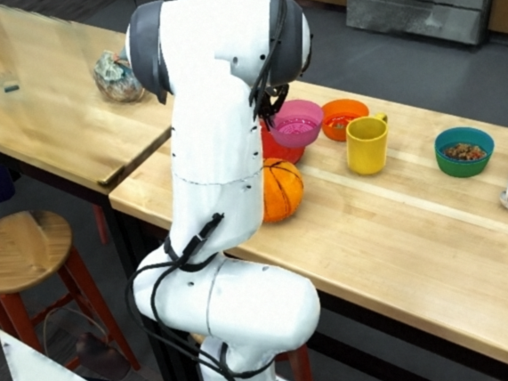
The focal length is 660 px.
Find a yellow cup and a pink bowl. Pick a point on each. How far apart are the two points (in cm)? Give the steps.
Yellow cup: pixel (364, 144), depth: about 139.2 cm
Pink bowl: pixel (303, 115), depth: about 141.9 cm
Gap across the image: about 14.1 cm
Depth gap = 141.9 - 139.2 = 2.7 cm
Straight-line distance = sqrt(gap across the image^2 + depth gap^2) = sqrt(14.1^2 + 2.7^2) = 14.4 cm
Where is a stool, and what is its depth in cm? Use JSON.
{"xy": [17, 238], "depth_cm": 197.7}
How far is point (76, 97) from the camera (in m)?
1.880
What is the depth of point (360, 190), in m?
1.427
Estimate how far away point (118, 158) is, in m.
1.649
